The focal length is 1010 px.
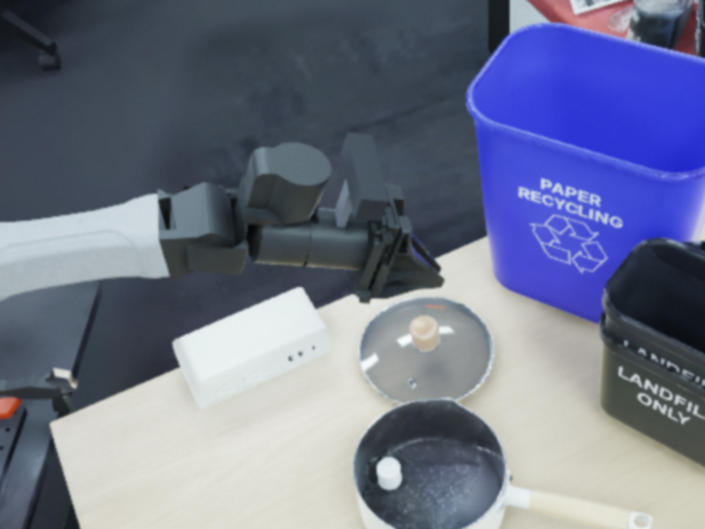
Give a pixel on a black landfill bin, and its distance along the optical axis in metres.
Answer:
[673, 309], 1.144 metres

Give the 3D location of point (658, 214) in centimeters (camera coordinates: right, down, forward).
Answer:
(32.6, -5.3, 107.0)

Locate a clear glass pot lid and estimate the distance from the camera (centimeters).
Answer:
(449, 333), 126.0 centimeters

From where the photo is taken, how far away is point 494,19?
271.8 cm

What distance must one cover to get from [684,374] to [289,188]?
45.1 centimetres

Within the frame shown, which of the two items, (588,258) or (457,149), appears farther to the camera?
(457,149)

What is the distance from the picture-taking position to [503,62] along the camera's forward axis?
3.888 ft

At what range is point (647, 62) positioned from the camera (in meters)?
1.163

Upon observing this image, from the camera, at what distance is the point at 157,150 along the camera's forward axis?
106.15 inches

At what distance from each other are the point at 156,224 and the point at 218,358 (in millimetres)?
350

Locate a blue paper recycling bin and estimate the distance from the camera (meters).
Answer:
(598,119), 1.256 meters

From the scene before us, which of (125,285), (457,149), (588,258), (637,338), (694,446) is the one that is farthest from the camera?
(457,149)

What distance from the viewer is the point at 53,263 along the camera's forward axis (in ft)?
3.008

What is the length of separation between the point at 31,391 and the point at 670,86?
85.4 centimetres

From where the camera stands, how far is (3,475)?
1.241m

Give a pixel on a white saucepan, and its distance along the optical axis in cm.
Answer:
[448,434], 118.1 cm

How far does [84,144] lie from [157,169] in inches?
9.70

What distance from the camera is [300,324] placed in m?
1.252

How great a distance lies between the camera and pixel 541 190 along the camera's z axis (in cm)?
113.5

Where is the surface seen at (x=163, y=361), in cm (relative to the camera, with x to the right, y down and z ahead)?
(-41.5, 21.2, 223.9)

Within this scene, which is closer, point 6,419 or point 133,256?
point 133,256
